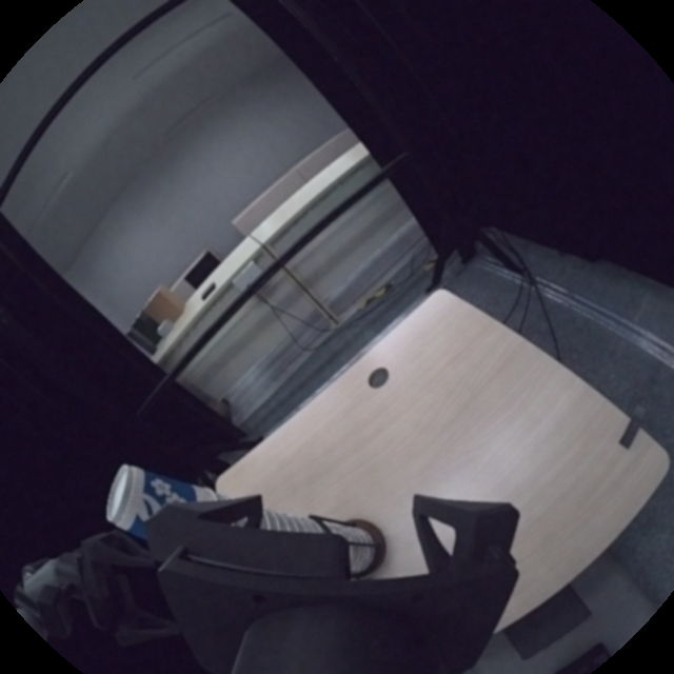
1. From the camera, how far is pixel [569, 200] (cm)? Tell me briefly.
Approximately 85.6 cm.
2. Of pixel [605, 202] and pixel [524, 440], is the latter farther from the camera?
No
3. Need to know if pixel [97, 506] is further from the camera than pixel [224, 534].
Yes
